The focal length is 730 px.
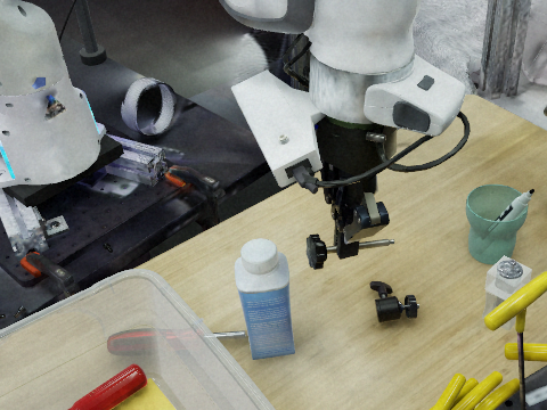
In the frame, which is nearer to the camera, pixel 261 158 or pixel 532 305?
pixel 532 305

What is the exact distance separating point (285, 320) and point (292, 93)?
0.29 meters

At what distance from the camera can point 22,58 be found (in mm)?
956

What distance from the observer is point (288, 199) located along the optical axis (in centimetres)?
107.7

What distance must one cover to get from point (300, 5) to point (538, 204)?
0.60 metres

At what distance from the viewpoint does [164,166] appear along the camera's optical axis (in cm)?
115.7

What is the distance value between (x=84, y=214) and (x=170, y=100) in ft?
0.94

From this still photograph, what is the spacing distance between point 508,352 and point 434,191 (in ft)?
1.42

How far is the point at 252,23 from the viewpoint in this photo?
23.42 inches

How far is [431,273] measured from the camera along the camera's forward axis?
0.94 meters

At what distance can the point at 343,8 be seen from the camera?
1.788 ft

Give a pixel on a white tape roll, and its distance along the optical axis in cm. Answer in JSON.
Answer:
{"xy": [166, 98], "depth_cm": 128.4}

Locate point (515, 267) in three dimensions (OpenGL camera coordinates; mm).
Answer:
(275, -70, -819)

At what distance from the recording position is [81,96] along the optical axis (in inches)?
42.94

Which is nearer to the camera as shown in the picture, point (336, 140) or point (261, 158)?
point (336, 140)

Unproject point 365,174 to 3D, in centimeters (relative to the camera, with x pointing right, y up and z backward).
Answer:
(6.9, 2.3, -54.9)

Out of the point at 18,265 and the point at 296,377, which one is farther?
the point at 18,265

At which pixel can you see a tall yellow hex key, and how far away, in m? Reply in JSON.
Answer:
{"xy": [538, 284], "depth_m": 0.602}

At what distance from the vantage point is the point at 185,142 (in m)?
1.25
